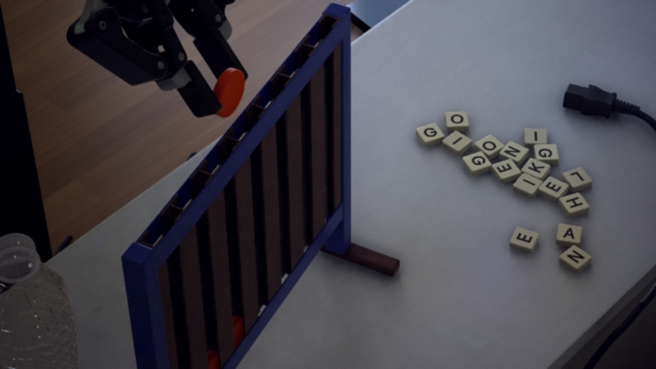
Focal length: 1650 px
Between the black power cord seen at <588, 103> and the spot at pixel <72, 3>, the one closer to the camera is the black power cord seen at <588, 103>.
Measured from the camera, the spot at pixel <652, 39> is 150 cm away.
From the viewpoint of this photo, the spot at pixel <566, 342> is 125 cm away.
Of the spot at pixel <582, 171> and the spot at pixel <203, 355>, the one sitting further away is the spot at pixel <582, 171>.
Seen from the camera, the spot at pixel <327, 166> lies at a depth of 124 cm.
